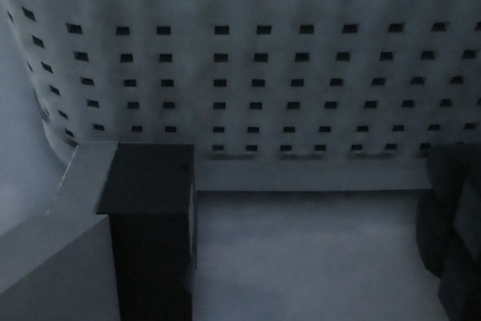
how far is the spot at 321,240 in front of gripper along the direction its pointing
In mm, please. Leave out the unit. 12
What distance lies between the spot at 32,80 and the tips of the gripper (mm)? Leave out the unit. 42
In the approach direction, what's the distance between the fingertips and the spot at 323,280 (mm)? Leave out the unit. 6
Determine the left-right offset of the spot at 323,280 from the fingertips. In mm, please. 5 to the right
